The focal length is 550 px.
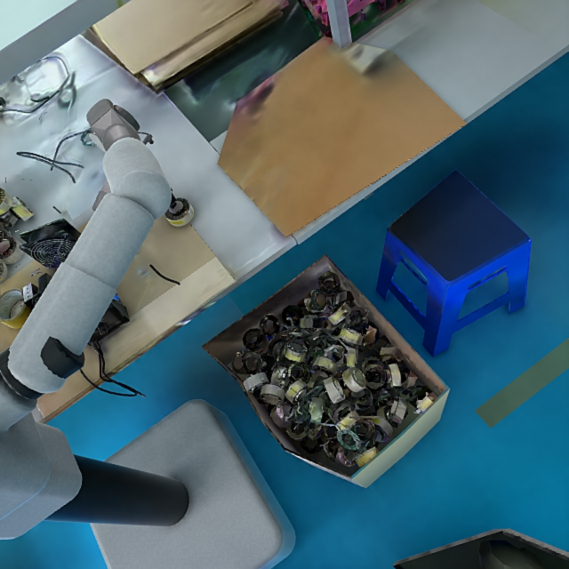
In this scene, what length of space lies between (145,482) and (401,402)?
2.220 ft

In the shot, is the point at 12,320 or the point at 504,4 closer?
the point at 12,320

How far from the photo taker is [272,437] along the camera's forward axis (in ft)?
6.059

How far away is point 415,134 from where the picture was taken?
1313mm

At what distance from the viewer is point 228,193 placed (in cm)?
137.2

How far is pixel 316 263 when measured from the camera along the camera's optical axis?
1602 mm

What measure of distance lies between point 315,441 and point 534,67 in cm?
112.7

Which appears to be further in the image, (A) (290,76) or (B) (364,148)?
(A) (290,76)

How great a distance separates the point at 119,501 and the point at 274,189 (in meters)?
0.799

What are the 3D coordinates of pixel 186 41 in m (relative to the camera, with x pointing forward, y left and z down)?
(1.600, 0.287, -0.710)

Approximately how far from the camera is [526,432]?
167.9cm

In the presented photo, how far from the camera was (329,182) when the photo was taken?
1.312 m

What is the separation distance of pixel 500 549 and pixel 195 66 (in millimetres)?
1566

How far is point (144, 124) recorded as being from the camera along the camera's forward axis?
1538 mm

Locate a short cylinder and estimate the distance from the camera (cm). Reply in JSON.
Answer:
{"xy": [20, 211], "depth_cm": 143.7}

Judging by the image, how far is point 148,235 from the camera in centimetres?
137.1

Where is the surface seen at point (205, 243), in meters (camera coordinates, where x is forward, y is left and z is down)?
(1.324, 0.190, -0.100)

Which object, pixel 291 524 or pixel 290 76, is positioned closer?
pixel 290 76

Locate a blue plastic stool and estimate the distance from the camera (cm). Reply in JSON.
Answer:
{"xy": [431, 241], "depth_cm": 150.8}

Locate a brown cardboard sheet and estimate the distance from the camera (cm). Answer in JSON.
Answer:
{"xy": [279, 163], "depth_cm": 136.9}
